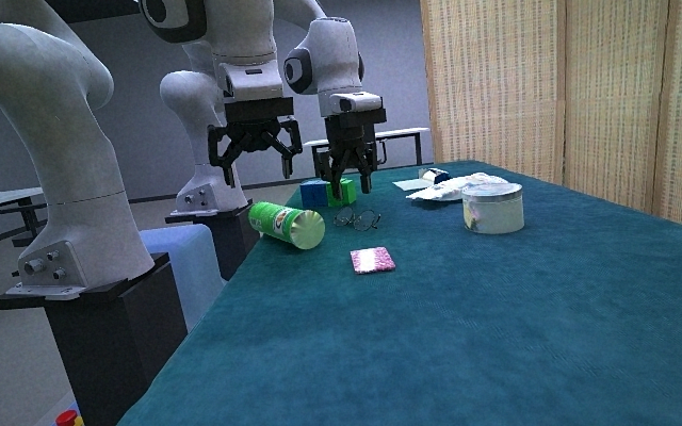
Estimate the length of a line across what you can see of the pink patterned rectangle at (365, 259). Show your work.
True size ≈ 5.7 cm
Endpoints: (352, 261), (388, 256)
Apparent size = sqrt((388 - 352)^2 + (261 - 256)^2) = 36 px
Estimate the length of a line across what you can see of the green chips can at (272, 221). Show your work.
True size ≈ 6.5 cm
Endpoints: (268, 235), (277, 205)
Apparent size = sqrt((277 - 268)^2 + (235 - 205)^2) = 31 px
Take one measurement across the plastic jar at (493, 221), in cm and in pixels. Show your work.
True size ≈ 5.5 cm
Endpoints: (492, 202), (494, 234)
Apparent size = sqrt((494 - 492)^2 + (234 - 202)^2) = 32 px
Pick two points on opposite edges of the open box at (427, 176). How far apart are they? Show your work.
True size ≈ 14.6 cm
Endpoints: (397, 187), (444, 171)
Apparent size = sqrt((444 - 397)^2 + (187 - 171)^2) = 50 px
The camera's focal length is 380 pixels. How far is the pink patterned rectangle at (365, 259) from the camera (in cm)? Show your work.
Distance from the camera = focal length * true size / apparent size = 380 * 5.7 / 36 = 60.2 cm
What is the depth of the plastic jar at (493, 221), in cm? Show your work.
Distance from the camera = focal length * true size / apparent size = 380 * 5.5 / 32 = 65.3 cm
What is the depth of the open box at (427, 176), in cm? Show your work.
Distance from the camera = focal length * true size / apparent size = 380 * 14.6 / 50 = 111.0 cm
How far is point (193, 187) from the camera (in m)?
1.07
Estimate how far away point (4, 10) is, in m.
0.54
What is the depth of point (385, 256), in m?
0.59
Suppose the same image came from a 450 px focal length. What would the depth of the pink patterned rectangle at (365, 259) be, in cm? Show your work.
Distance from the camera = focal length * true size / apparent size = 450 * 5.7 / 36 = 71.2 cm
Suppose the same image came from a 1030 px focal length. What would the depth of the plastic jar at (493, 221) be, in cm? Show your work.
Distance from the camera = focal length * true size / apparent size = 1030 * 5.5 / 32 = 177.0 cm
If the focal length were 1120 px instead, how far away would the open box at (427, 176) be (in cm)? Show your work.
Distance from the camera = focal length * true size / apparent size = 1120 * 14.6 / 50 = 327.0 cm
